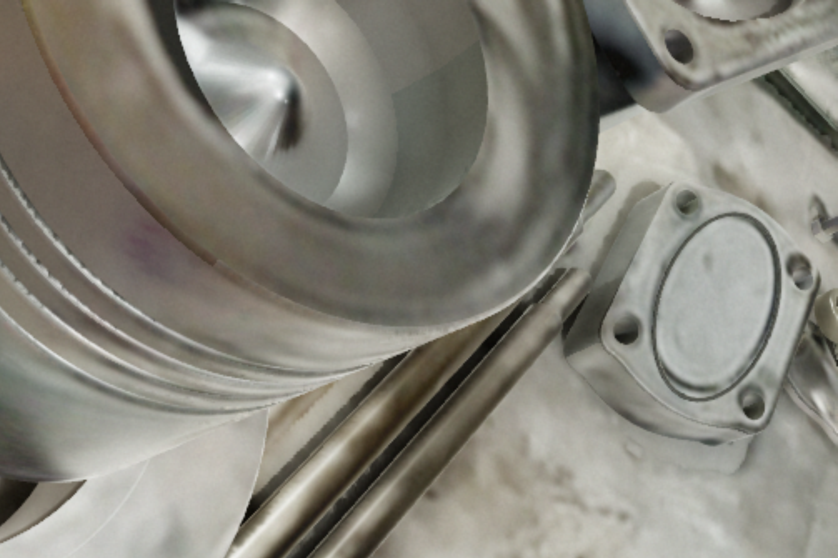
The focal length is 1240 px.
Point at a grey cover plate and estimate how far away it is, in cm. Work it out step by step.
Pixel: (727, 305)
Endpoints: (601, 268), (791, 362)
Apparent size = √((791 - 601)² + (362 - 268)²) = 212 px
Real size ≈ 7.3 cm
Distance = focal length × real size / apparent size = 1240 × 7.3 / 212 = 42.7 cm
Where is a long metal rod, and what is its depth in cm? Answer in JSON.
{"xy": [372, 518], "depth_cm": 32.1}
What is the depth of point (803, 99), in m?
0.489
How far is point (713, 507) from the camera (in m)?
0.402
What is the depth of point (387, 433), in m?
0.331
